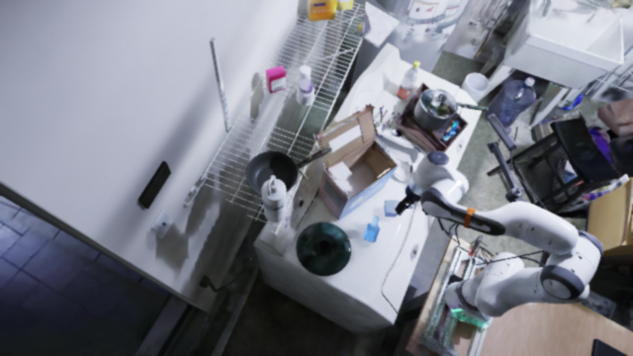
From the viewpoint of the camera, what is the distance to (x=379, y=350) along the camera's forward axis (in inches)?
85.73

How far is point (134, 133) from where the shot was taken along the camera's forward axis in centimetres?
88.1

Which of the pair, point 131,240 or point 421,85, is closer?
point 131,240

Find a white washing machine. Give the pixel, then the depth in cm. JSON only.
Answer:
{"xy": [392, 283], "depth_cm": 156.4}

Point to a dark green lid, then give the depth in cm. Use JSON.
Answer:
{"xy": [321, 254], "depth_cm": 155.4}

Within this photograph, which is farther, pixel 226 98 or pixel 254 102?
pixel 254 102

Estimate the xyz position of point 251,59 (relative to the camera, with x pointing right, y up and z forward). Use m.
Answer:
(-0.263, 0.480, 1.445)

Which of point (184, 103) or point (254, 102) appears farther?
point (254, 102)

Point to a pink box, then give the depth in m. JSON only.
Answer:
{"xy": [276, 76], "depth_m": 1.496}

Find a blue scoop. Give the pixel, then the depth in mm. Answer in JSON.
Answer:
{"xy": [370, 236], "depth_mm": 1621}

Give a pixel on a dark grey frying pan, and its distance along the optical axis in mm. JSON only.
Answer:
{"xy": [278, 162], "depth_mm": 1399}

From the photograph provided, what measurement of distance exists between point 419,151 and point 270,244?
36.16 inches

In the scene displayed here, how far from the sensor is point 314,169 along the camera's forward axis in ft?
5.34

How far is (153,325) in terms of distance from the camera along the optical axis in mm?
2146

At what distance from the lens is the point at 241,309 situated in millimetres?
2306

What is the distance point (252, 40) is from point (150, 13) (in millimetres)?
630

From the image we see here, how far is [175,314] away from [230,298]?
338mm

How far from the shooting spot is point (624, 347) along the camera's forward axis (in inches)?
63.76

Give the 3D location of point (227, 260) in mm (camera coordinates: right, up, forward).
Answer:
(-553, -516, 2224)

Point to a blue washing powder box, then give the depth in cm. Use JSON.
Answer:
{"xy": [363, 156], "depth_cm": 167.4}

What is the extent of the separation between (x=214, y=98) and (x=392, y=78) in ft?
3.88

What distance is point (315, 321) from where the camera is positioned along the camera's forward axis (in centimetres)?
232.0

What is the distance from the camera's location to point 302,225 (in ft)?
5.31
